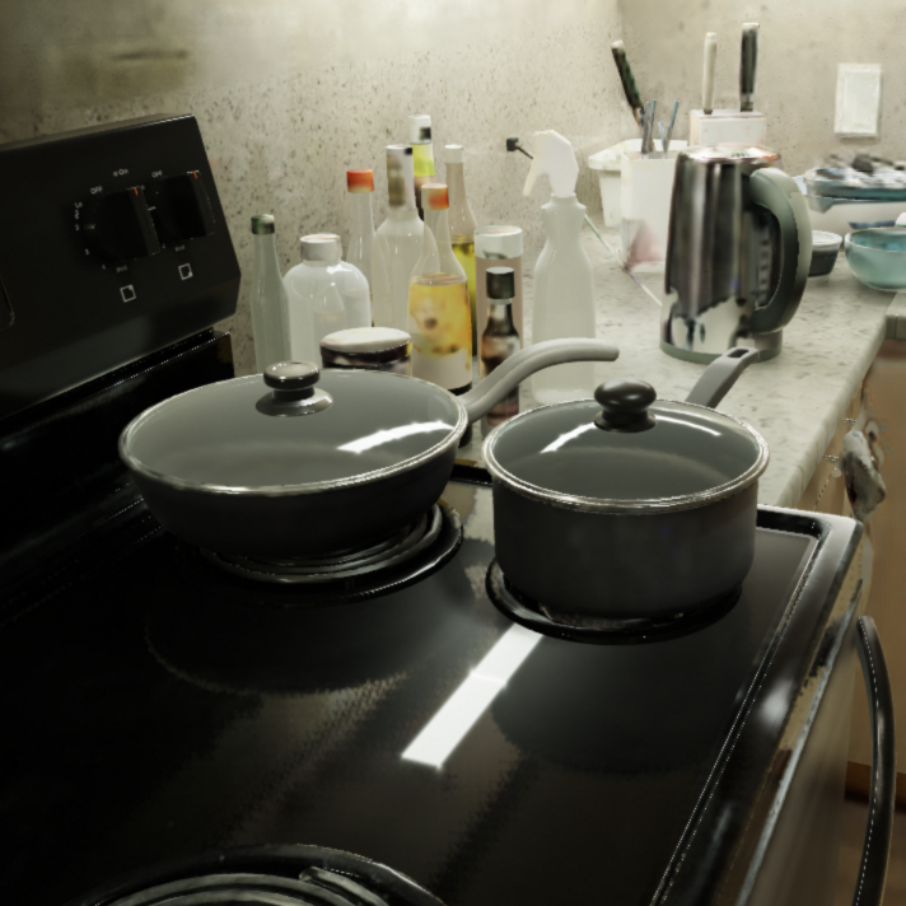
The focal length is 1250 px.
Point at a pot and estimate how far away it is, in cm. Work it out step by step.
Pixel: (641, 549)
Edge pixels: (495, 545), (754, 550)
Span in the image = sqrt((754 - 495)^2 + (550 - 545)^2) = 259 px
Actual span ≈ 17.5 cm
Distance from the camera = focal length * actual span / span in the image = 1250 * 17.5 / 259 = 84.5 cm
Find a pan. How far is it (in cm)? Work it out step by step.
Pixel: (206, 528)
Edge pixels: (155, 517), (442, 493)
Span in the image = sqrt((442 - 155)^2 + (517 - 493)^2) = 288 px
Actual span ≈ 20.9 cm
Distance from the camera = focal length * actual span / span in the image = 1250 * 20.9 / 288 = 90.7 cm
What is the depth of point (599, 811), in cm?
65.7
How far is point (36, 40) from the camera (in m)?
1.042
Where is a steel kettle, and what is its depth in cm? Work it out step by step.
Pixel: (713, 250)
Edge pixels: (666, 249), (810, 260)
Span in the image = sqrt((810 - 666)^2 + (260 - 249)^2) = 144 px
Actual span ≈ 17.8 cm
Distance from the camera = focal length * actual span / span in the image = 1250 * 17.8 / 144 = 154.5 cm
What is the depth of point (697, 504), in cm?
77.7
